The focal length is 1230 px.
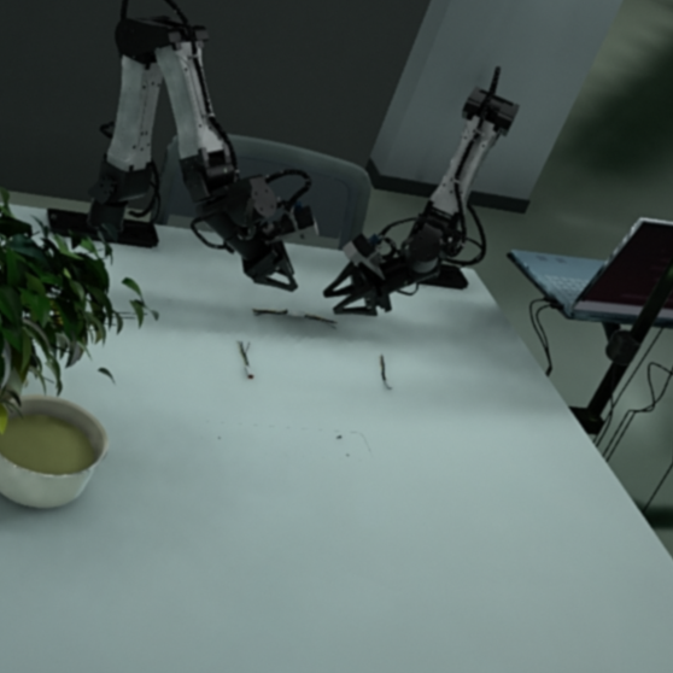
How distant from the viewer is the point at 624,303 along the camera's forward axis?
2255mm

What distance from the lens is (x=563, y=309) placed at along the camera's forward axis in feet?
7.383

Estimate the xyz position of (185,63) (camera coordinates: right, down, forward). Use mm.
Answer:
(-244, -440, 1976)

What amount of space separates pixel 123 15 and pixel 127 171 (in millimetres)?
261

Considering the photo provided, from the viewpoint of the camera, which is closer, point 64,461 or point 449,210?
point 64,461

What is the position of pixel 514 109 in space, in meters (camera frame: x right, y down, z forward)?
(0.325, -0.416, 2.244)

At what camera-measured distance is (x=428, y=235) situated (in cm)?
213.9

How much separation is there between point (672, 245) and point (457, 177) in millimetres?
395

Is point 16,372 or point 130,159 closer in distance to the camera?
point 16,372

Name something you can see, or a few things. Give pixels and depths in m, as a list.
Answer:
- bowl [12,474]: 1.573 m

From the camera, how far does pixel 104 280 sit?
5.336ft

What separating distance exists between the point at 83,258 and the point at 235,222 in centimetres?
40.5

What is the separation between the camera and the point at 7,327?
1.464 metres

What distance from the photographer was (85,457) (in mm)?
1646

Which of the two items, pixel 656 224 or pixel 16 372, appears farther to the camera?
pixel 656 224

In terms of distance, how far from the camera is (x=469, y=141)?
7.211 feet

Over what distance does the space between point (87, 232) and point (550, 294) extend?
857 millimetres

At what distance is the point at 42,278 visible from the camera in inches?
60.56
